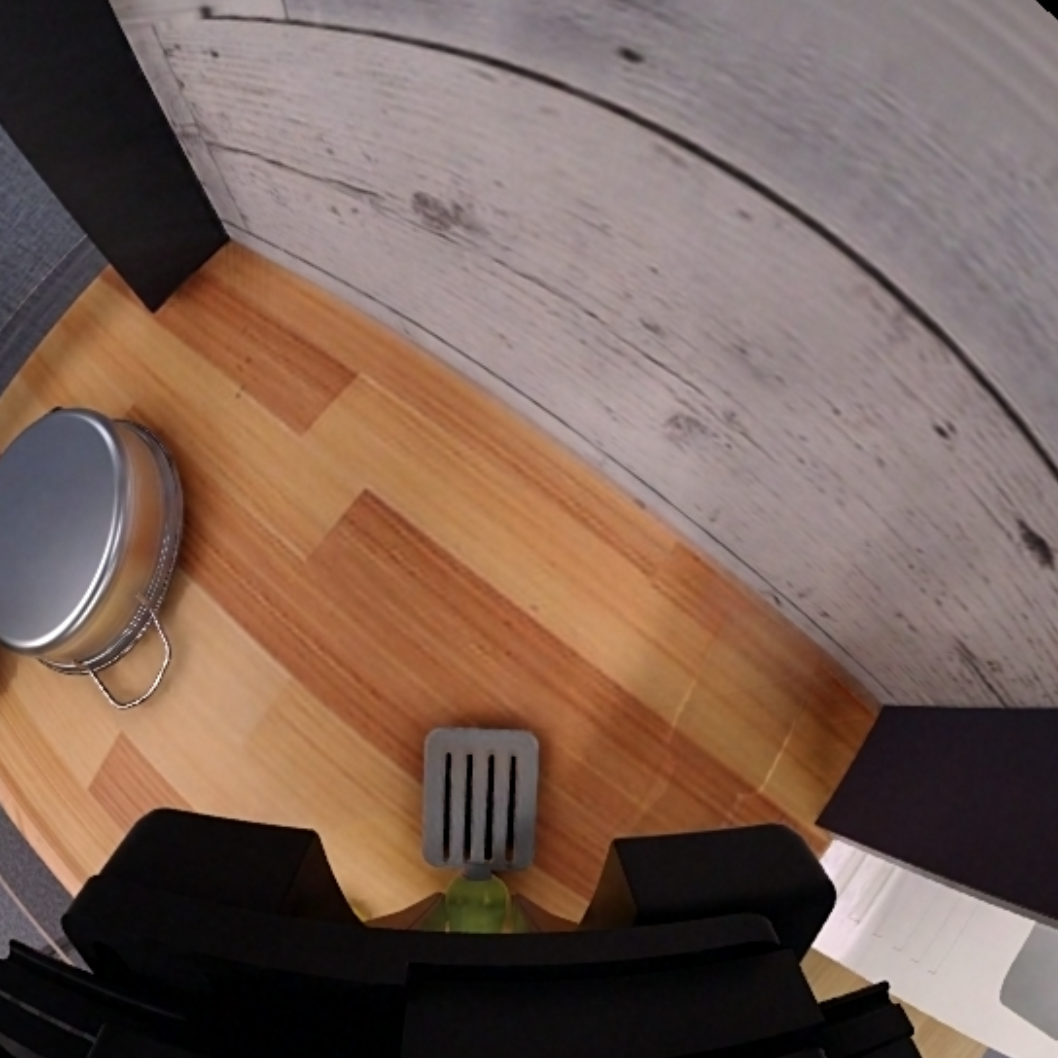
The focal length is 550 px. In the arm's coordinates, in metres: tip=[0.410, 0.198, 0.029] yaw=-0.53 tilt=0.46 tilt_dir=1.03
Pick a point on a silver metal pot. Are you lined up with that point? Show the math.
Silver metal pot: at (67, 506)
Spot straight below the gripper: (479, 889)
Gap right in the image ≈ -0.134 m
Gap up in the image ≈ 0.114 m
Image right, in the arm's axes = (cos(yaw), sin(yaw)) = (cos(-0.53), sin(-0.53)) = (0.863, -0.506)
Image up, in the arm's axes = (-sin(yaw), cos(yaw)) = (0.506, 0.863)
Move = gap right · image right + gap up · image up = -0.134 · (0.863, -0.506) + 0.114 · (0.506, 0.863) = (-0.058, 0.166) m
Target = tip + move = (0.410, 0.198) + (-0.058, 0.166) = (0.352, 0.364) m
Distance to move = √((-0.058)² + 0.166²) = 0.176 m
Lined up (within 0.02 m)? 0.176 ≥ 0.02, so no
